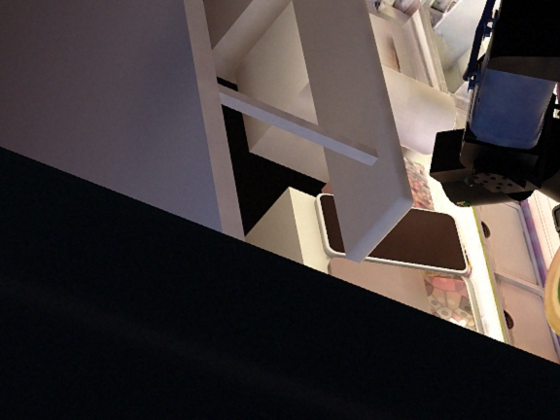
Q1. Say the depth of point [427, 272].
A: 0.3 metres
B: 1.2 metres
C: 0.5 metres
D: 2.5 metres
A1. D

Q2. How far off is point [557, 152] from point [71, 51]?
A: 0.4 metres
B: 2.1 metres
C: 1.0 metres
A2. A

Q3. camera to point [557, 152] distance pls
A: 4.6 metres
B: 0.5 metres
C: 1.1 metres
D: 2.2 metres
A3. D

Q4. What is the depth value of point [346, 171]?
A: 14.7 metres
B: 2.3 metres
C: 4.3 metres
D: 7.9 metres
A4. B

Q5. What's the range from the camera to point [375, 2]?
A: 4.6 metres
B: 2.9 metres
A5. B

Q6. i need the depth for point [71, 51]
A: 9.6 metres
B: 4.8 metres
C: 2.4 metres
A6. C

